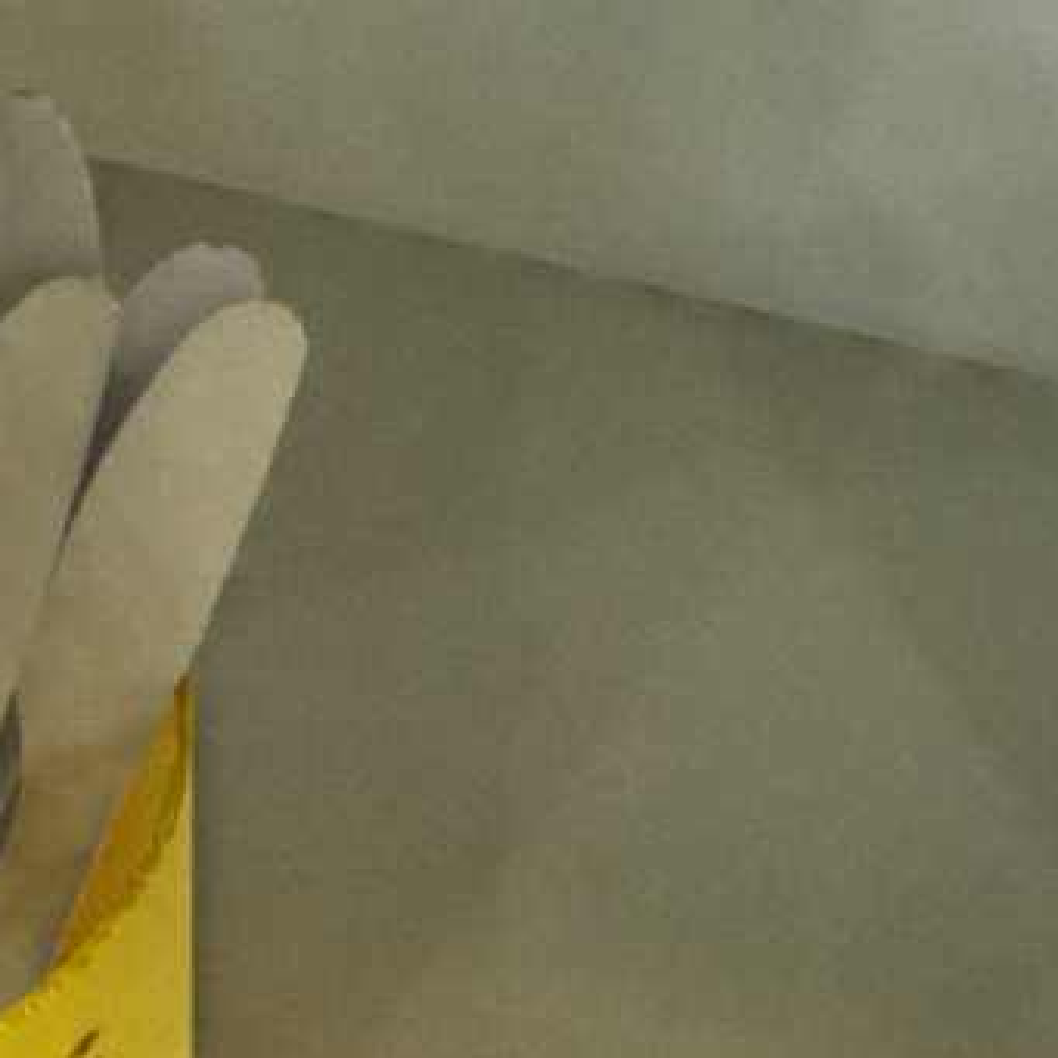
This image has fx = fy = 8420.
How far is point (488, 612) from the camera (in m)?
1.102
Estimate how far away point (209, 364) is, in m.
0.946
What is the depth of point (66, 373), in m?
0.957
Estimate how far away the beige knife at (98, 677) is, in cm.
99.7
